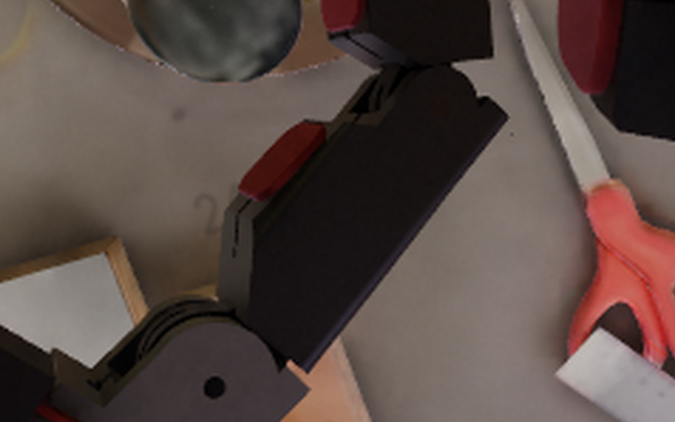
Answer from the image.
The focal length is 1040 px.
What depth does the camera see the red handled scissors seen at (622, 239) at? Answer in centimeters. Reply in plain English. It's 42.0cm away.
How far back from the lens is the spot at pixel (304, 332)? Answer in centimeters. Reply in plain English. I'd estimate 27.3cm.
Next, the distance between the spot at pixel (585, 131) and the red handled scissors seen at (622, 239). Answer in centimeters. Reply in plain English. Around 4.6cm, point to point.
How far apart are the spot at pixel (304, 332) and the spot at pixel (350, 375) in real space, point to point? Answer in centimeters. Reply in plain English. It comes to 18.0cm.
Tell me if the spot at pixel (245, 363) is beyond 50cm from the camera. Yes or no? no
